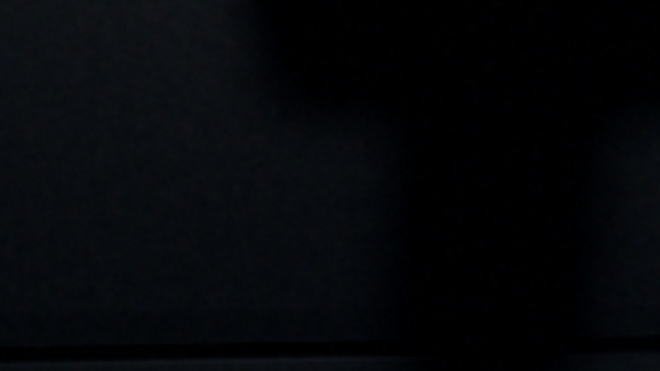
**Question:** What is the direct line distance between the surface at [78, 112] and the surface at [377, 163]? Answer in a sentence.
**Answer:** The direct distance between the surface at [78, 112] and the surface at [377, 163] works out to 1.2 inches.

**Question:** What is the direct line distance between the surface at [404, 219] and the surface at [447, 124]? Answer in a sentence.
**Answer:** The direct distance between the surface at [404, 219] and the surface at [447, 124] works out to 0.5 inches.

**Question:** What is the direct line distance between the surface at [578, 134] and the surface at [564, 61]? Answer in a sentence.
**Answer:** The direct distance between the surface at [578, 134] and the surface at [564, 61] works out to 0.3 inches.

